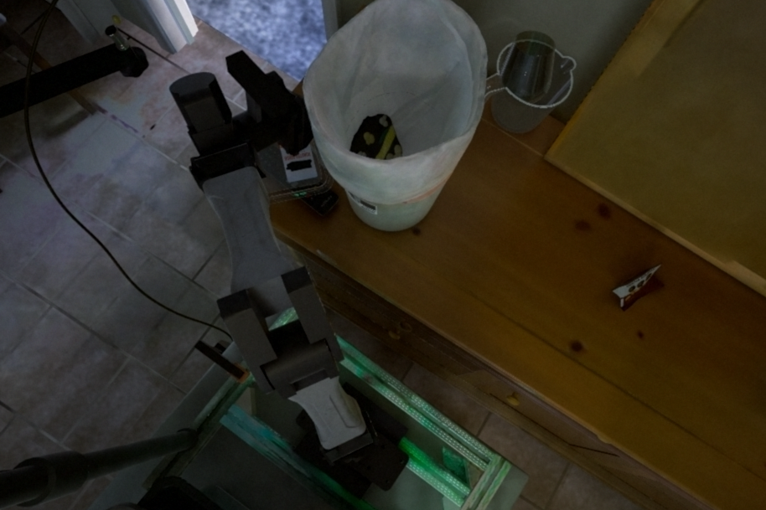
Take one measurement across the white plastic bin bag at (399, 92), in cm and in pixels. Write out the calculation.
Physical size ≈ 25.9 cm
Opposite edges: (336, 180), (461, 8)
Size in the image = √((461 − 336)² + (180 − 8)²) = 213 px
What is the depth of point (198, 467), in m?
0.851
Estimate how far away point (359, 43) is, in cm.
62.5
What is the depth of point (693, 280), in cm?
90.3
